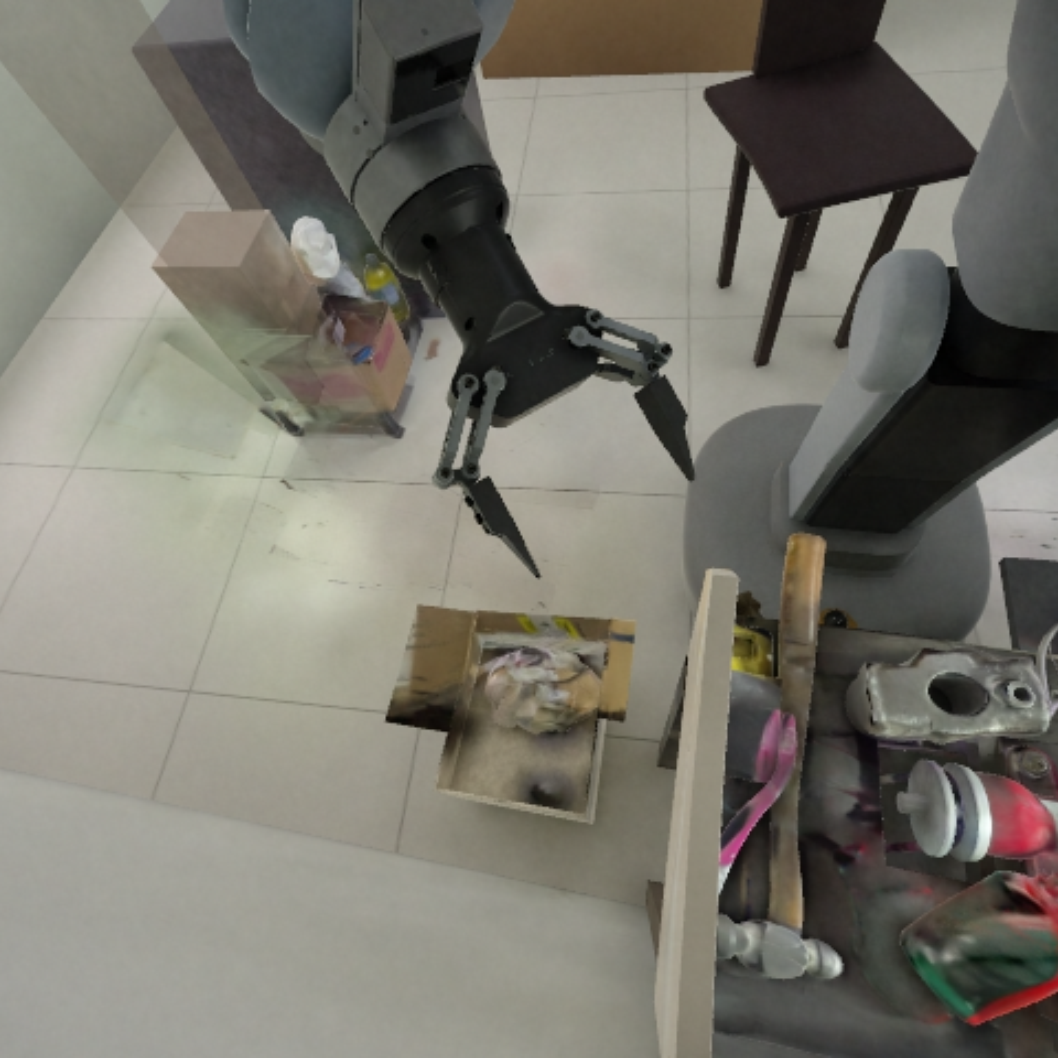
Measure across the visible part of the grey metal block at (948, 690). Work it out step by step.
Physical size ≈ 6.1 cm
Edges: (948, 650), (948, 742)
Size in the image = 742 − 650 = 92 px
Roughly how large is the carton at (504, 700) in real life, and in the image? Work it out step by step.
Physical size ≈ 39.7 cm
Edges: (396, 680), (605, 720)
Size in the image = √((605 − 396)² + (720 − 680)²) = 213 px
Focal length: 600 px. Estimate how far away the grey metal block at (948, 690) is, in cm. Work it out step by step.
Distance = focal length × physical size ÷ size in the image = 600 × 6.1 ÷ 92 = 39.8 cm
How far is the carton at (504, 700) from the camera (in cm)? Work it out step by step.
Distance = focal length × physical size ÷ size in the image = 600 × 39.7 ÷ 213 = 111.8 cm
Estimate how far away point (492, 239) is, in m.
0.297
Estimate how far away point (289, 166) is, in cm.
150.3
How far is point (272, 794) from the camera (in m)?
1.317
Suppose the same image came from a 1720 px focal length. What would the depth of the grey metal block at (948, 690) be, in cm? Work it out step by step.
Distance = focal length × physical size ÷ size in the image = 1720 × 6.1 ÷ 92 = 114.0 cm
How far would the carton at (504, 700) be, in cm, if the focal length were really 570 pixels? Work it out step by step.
Distance = focal length × physical size ÷ size in the image = 570 × 39.7 ÷ 213 = 106.2 cm
